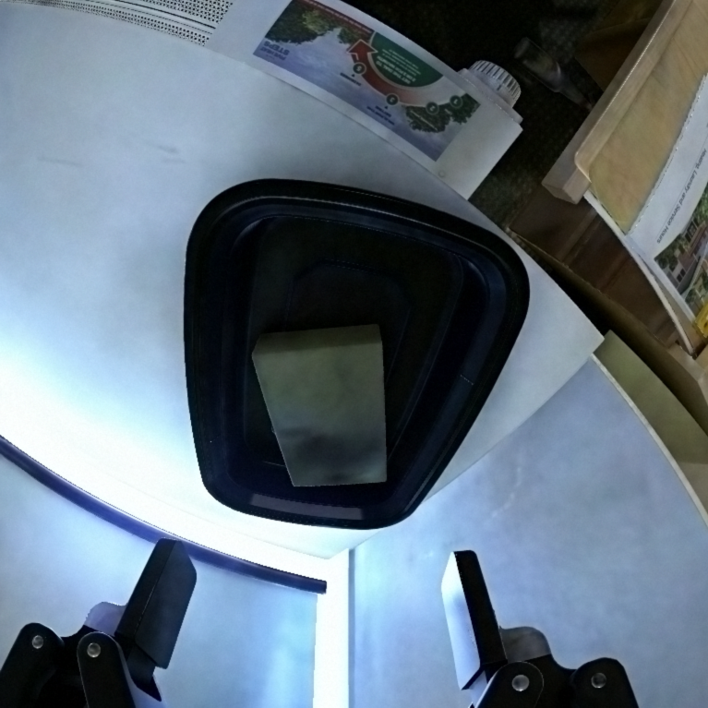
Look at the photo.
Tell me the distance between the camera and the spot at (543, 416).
8.9 inches
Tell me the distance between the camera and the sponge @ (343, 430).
7.9 inches
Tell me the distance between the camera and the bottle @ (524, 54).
22.4 inches
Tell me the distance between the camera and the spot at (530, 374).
8.5 inches
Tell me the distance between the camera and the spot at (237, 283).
6.3 inches
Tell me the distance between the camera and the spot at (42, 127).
4.4 inches
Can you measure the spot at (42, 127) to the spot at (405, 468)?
12.6 inches
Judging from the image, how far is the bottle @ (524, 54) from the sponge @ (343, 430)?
39.0 inches
